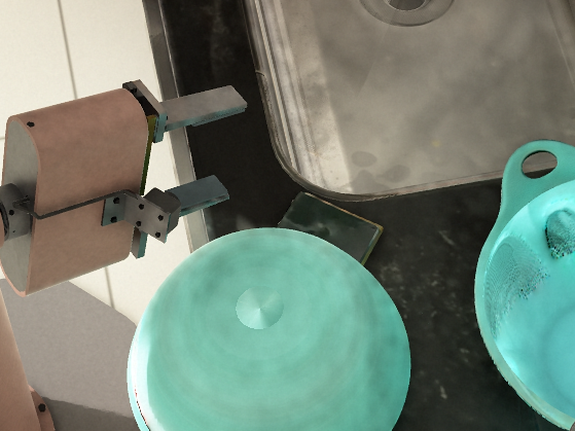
Input: Looking at this photo, what's the depth of the turquoise bowl located at (306, 354) in m? Leave out the unit.
Output: 1.28
Input: Looking at this photo, what's the depth of the spot at (535, 325) in m? Leave out the unit.
Output: 1.40
Input: Looking at this photo, what's the depth of the spot at (49, 313) in m? Leave out the unit.
Output: 2.40
Input: Looking at this photo, what's the depth of the spot at (123, 376) in m? Leave out the unit.
Output: 2.35
Input: Looking at this photo, what's the depth of the spot at (230, 292) in m? Leave out the unit.
Output: 1.30
Input: Looking at this photo, what's the depth of the spot at (200, 416) in m? Leave out the unit.
Output: 1.29
Input: How far are the turquoise bowl located at (306, 354) and the spot at (49, 313) from each other in m? Leave out the unit.
Output: 1.17
